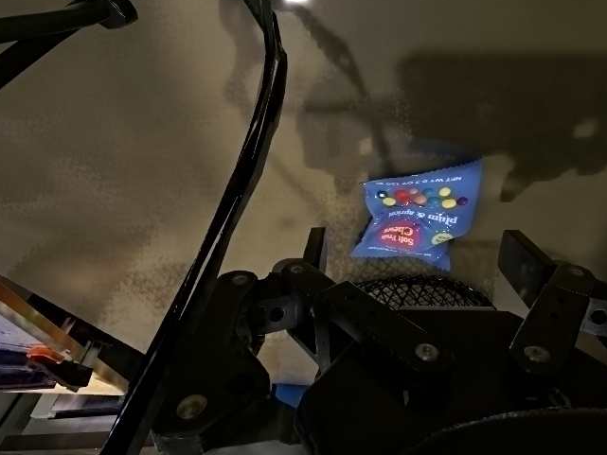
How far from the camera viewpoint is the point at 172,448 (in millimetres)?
66

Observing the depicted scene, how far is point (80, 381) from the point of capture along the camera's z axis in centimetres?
61.2

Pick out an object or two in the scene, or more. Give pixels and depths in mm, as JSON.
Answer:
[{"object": "black wire mesh basket", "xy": [382, 283], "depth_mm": 245}, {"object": "blue snack packet", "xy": [418, 209], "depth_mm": 174}]

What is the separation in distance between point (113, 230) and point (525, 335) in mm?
248

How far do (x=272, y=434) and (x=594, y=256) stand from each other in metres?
0.246

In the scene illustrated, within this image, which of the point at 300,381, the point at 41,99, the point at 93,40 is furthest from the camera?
the point at 300,381

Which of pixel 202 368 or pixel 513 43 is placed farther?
pixel 513 43

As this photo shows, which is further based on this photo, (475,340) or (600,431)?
(475,340)

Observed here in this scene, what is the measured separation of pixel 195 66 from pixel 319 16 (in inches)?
2.29

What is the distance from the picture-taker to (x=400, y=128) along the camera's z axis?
15.1 cm

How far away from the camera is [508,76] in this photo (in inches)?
4.90

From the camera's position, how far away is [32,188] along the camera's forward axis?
22.3 centimetres

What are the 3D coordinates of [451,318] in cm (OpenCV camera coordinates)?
(4.4, 2.7, 8.8)

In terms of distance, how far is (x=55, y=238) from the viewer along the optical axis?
25.9cm

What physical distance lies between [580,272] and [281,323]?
10.8 cm

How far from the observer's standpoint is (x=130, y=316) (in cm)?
34.0

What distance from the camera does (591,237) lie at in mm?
181

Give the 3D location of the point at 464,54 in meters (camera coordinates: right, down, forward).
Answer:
(0.068, -0.072, 0.123)
